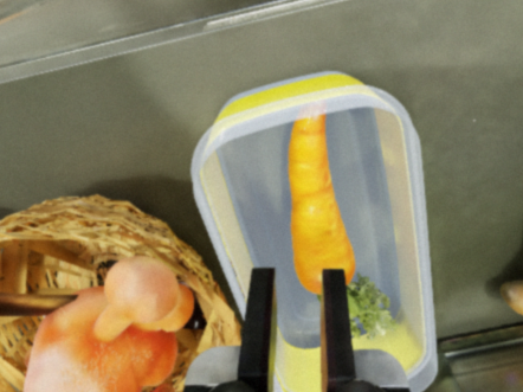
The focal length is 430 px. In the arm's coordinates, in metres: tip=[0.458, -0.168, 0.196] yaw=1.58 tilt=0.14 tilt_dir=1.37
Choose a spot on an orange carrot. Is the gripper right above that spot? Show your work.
Orange carrot: pixel (320, 227)
Where the gripper would land: (267, 107)
Error right in the picture ≈ 0.027 m
Error up in the picture ≈ -0.064 m
Picture right, in the arm's axes = (cos(yaw), sin(yaw)) = (cos(1.58), sin(1.58)) = (-0.009, 1.000)
Picture up, in the arm's axes = (-sin(yaw), cos(yaw)) = (-1.000, -0.009)
Move = error right · picture right + error up · picture up = 0.027 · (-0.009, 1.000) + (-0.064) · (-1.000, -0.009) = (0.064, 0.028) m
Target = tip + move = (0.458, -0.168) + (0.064, 0.028) = (0.522, -0.140) m
Distance to move = √(0.064² + 0.028²) = 0.070 m
Lined up (within 0.02 m)? 0.070 ≥ 0.02, so no
